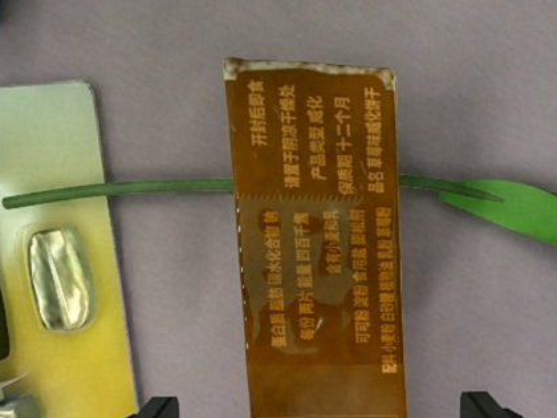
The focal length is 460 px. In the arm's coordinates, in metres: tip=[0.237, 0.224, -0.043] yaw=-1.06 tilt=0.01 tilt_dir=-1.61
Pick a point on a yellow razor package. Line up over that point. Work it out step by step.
Yellow razor package: at (56, 333)
Spot straight below the gripper: (319, 365)
Error right in the image: about -0.105 m
Error up in the image: about 0.017 m
Image right, in the arm's axes = (cos(yaw), sin(yaw)) = (cos(-1.06), sin(-1.06)) = (0.489, -0.872)
Image up, in the arm's axes = (-sin(yaw), cos(yaw)) = (0.872, 0.489)
Move = error right * image right + error up * image up = -0.105 * (0.489, -0.872) + 0.017 * (0.872, 0.489) = (-0.037, 0.100) m
New position = tip + move = (0.237, 0.224) + (-0.037, 0.100) = (0.200, 0.324) m
Distance to move = sqrt((-0.037)^2 + 0.100^2) = 0.107 m
Lined up to begin with (within 0.02 m)? 0.107 >= 0.02, so no
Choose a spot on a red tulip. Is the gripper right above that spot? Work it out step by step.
Red tulip: at (512, 210)
Spot straight below the gripper: (319, 365)
Error right in the image: about 0.077 m
Error up in the image: about 0.064 m
Image right, in the arm's axes = (cos(yaw), sin(yaw)) = (cos(-1.06), sin(-1.06)) = (0.489, -0.872)
Image up, in the arm's axes = (-sin(yaw), cos(yaw)) = (0.872, 0.489)
Move = error right * image right + error up * image up = 0.077 * (0.489, -0.872) + 0.064 * (0.872, 0.489) = (0.093, -0.036) m
New position = tip + move = (0.237, 0.224) + (0.093, -0.036) = (0.330, 0.188) m
Distance to move = sqrt(0.093^2 + (-0.036)^2) = 0.100 m
Lined up (within 0.02 m)? 0.100 >= 0.02, so no
